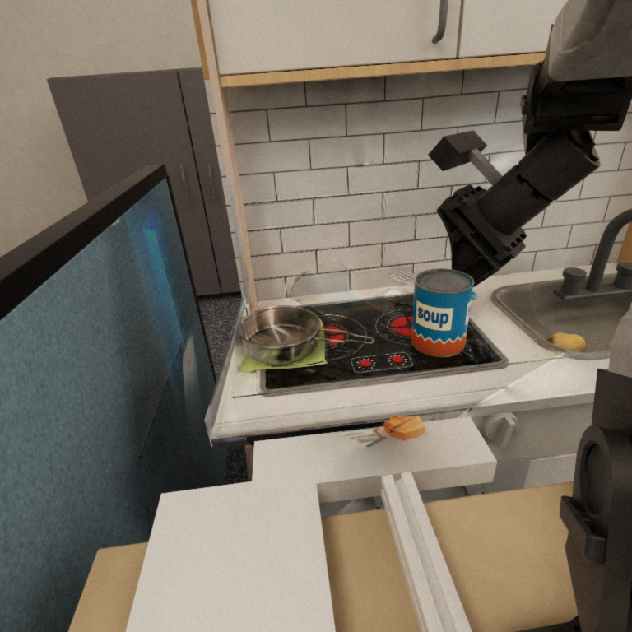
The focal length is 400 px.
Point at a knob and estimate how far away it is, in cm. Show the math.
Location: (499, 429)
Opposite edges: (489, 440), (512, 413)
Apparent size = √((512 - 489)² + (440 - 413)²) = 35 px
Actual size ≈ 3.6 cm
Distance from the camera = focal length · actual size / apparent size = 400 · 3.6 / 35 = 41.1 cm
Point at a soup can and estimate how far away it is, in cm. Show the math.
Location: (445, 310)
Opposite edges: (440, 356), (444, 269)
Apparent size = √((444 - 440)² + (356 - 269)²) = 87 px
Actual size ≈ 10.4 cm
Distance from the camera = focal length · actual size / apparent size = 400 · 10.4 / 87 = 47.8 cm
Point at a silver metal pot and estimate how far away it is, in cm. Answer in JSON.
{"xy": [292, 323], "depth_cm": 54.0}
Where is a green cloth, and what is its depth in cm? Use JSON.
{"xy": [255, 365], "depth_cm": 47.0}
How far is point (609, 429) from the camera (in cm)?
13.5
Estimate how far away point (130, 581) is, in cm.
23.3
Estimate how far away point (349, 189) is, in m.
0.564
